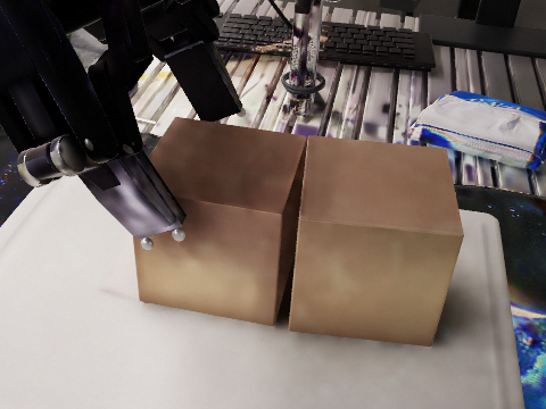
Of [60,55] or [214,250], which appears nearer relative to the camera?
[60,55]

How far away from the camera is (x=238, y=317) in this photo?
0.897ft

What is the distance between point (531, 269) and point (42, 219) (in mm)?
456

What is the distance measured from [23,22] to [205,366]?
5.59 inches

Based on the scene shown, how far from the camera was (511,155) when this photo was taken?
0.742m

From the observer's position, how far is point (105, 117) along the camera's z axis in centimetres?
20.0

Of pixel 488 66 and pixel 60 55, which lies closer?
pixel 60 55

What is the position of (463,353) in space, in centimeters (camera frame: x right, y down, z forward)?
(7.7, 6.1, 26.7)

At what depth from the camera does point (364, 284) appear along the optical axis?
25.1 cm

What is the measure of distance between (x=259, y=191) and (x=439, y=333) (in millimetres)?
99

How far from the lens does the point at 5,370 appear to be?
0.249 metres

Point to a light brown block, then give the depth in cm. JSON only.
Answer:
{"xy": [411, 232], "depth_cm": 23.3}

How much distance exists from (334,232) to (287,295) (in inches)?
2.43

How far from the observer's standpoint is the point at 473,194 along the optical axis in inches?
27.48

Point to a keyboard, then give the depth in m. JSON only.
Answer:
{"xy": [352, 36], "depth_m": 0.975}

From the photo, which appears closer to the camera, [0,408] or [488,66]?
[0,408]

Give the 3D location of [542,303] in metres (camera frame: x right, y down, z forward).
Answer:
(0.234, 0.087, 0.573)

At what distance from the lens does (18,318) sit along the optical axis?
0.270m

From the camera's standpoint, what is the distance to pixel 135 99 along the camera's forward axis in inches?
33.46
